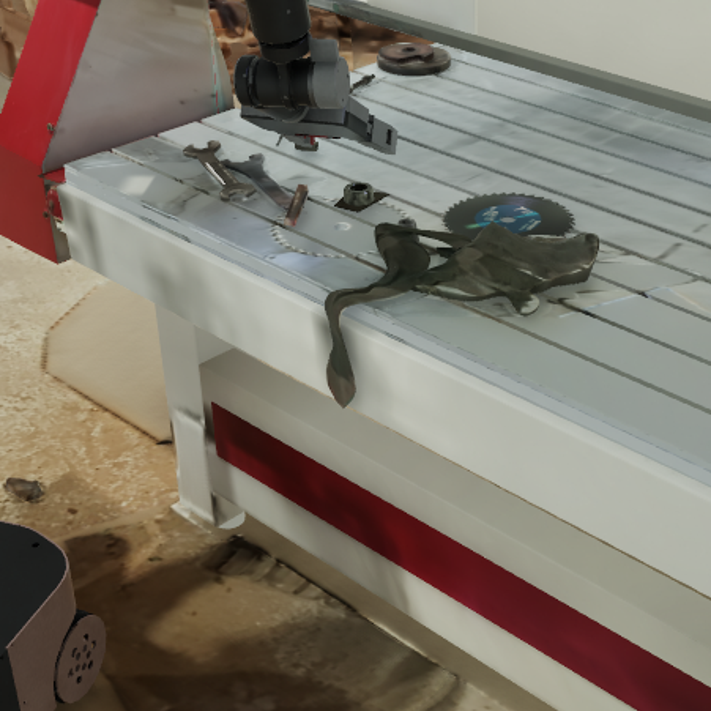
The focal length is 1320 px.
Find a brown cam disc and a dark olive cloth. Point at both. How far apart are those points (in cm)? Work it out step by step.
Brown cam disc: at (407, 52), depth ≈ 249.8 cm
Dark olive cloth: at (498, 270), depth ≈ 172.0 cm
Difference in the image plane ≈ 46.0 cm
Depth difference = 249.8 - 172.0 = 77.8 cm
Distance = √(difference in the image plane² + depth difference²) = √(46.0² + 77.8²) = 90.4 cm
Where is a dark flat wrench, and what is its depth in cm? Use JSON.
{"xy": [276, 193], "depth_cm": 197.4}
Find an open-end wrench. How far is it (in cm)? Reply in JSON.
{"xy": [207, 158], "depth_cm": 207.6}
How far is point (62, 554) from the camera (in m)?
2.061
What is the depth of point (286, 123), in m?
1.718
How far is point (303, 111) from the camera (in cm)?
167.2
